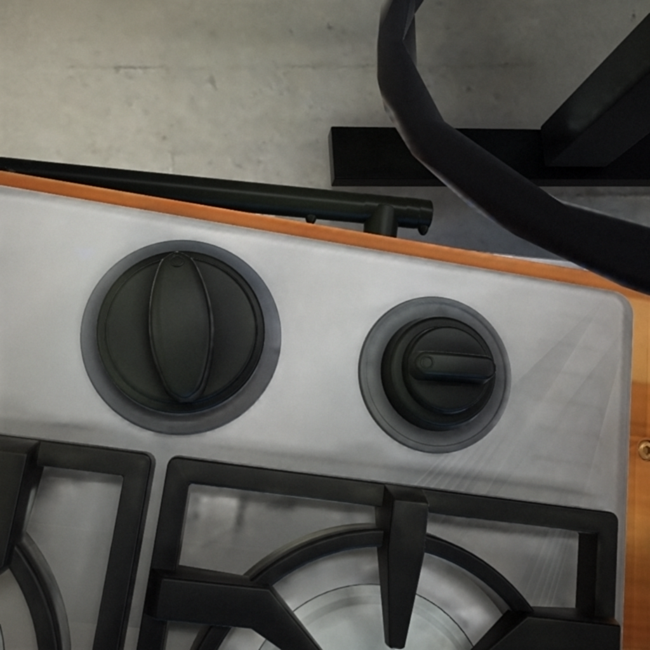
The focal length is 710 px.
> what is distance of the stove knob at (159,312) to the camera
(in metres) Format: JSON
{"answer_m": 0.195}
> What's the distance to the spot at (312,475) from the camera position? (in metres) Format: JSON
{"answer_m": 0.206}
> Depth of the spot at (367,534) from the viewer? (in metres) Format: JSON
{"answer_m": 0.201}
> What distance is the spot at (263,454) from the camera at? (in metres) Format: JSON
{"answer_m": 0.215}
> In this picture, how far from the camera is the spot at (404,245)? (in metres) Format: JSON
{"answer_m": 0.251}
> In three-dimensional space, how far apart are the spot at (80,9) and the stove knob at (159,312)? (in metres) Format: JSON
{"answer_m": 0.802}
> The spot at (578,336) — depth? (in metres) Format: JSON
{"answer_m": 0.239}
